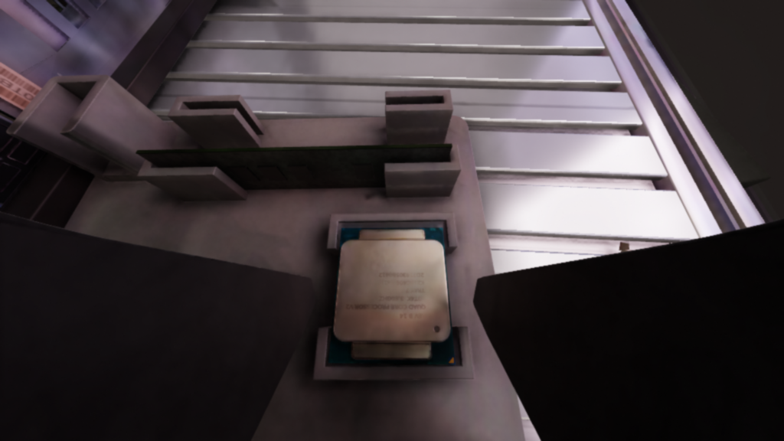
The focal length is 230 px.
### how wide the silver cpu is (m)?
0.044 m.

